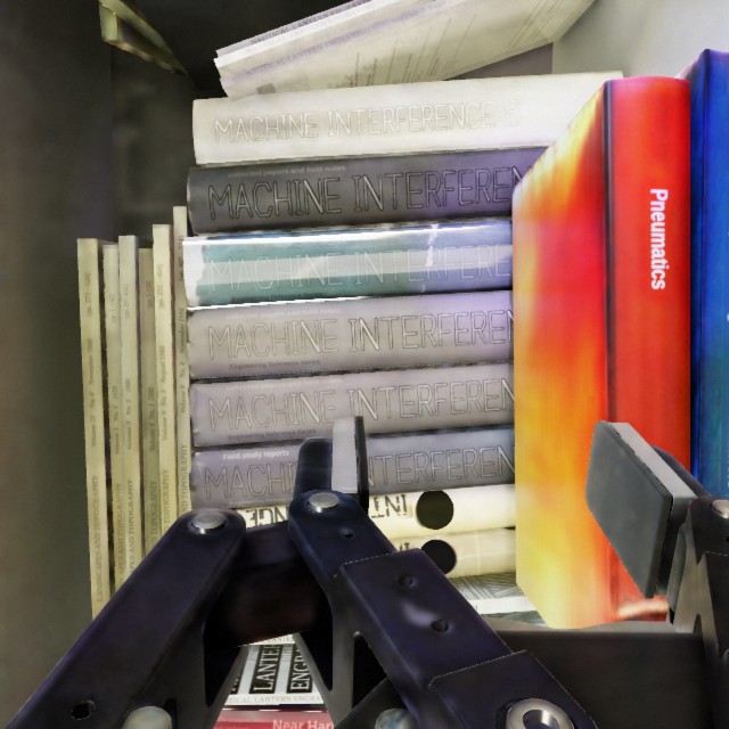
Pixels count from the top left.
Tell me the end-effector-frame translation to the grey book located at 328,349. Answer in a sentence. Using the gripper's own axes, the move from the fingertips to the grey book located at 328,349 is 4.1 centimeters left, 5.1 centimeters down and 24.8 centimeters forward.
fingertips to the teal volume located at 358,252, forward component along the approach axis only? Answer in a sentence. The forward distance from the fingertips along the approach axis to the teal volume located at 358,252 is 25.9 centimeters.
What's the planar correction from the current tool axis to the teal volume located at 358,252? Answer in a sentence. To aim the arm at the teal volume located at 358,252, jog it 2.3 centimeters left and 0.5 centimeters up.
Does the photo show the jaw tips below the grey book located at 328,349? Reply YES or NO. YES.
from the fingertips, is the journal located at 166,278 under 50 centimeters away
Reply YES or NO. YES
